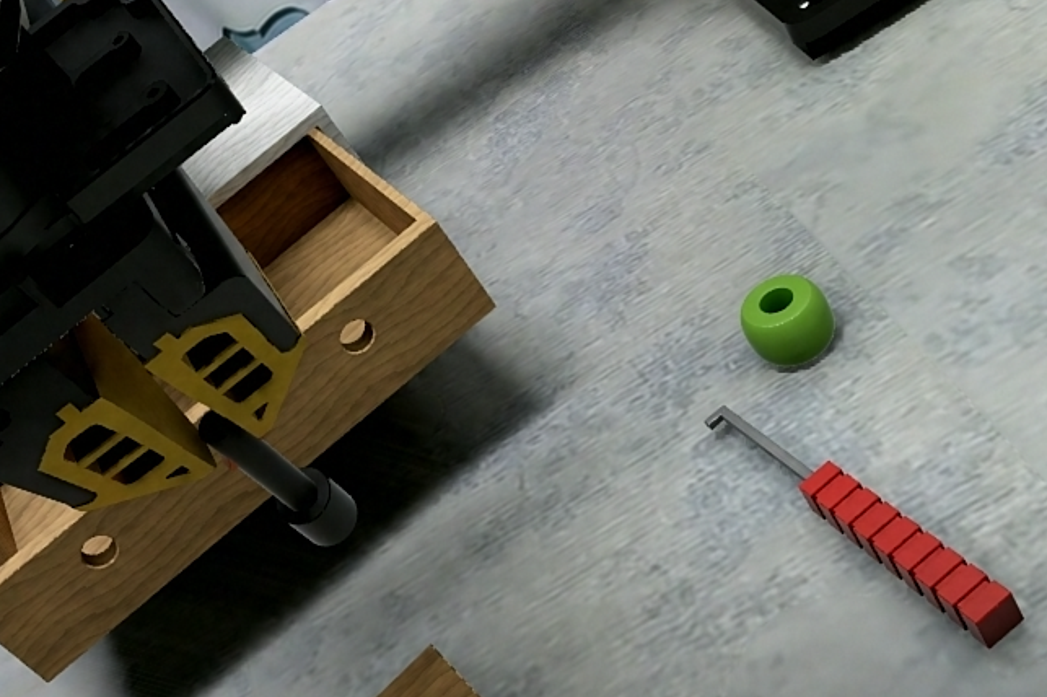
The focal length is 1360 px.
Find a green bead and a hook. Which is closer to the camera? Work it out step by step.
Green bead: pixel (780, 339), depth ≈ 43.4 cm
Hook: pixel (844, 499), depth ≈ 38.3 cm
Compare the depths: 38.3 < 43.4
Closer to the camera: hook
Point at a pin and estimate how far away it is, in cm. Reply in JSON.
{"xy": [313, 490], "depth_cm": 34.9}
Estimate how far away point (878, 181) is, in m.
0.485
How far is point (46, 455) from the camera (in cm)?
26.7
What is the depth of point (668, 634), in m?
0.398
